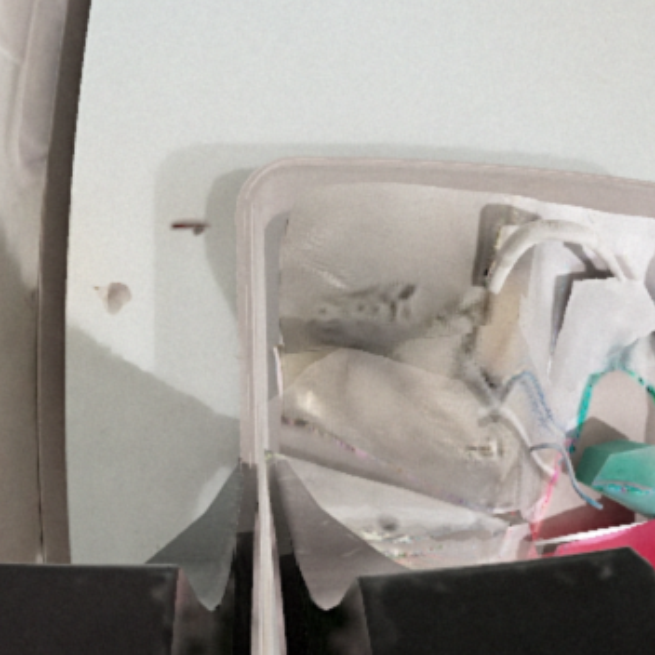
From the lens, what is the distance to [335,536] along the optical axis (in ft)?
0.291

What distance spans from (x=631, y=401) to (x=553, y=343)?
0.130ft

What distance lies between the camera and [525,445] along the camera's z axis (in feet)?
0.500

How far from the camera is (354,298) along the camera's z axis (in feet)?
0.477

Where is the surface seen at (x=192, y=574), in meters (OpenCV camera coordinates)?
(-0.018, 0.033, 0.074)

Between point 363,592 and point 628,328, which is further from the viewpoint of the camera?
point 628,328

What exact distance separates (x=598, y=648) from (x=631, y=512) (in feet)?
0.544

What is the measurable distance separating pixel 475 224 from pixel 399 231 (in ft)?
0.068

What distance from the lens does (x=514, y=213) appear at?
0.494ft

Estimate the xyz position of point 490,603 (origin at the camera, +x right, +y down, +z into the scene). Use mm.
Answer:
(9, 15, 31)

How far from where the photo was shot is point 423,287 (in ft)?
0.482

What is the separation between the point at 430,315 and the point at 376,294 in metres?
0.015

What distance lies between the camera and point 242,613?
80 mm

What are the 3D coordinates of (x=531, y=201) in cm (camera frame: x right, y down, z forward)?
(5.4, -3.3, 15.2)

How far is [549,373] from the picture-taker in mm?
156

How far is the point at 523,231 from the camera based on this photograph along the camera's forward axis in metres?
0.139

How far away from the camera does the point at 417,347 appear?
0.496 ft
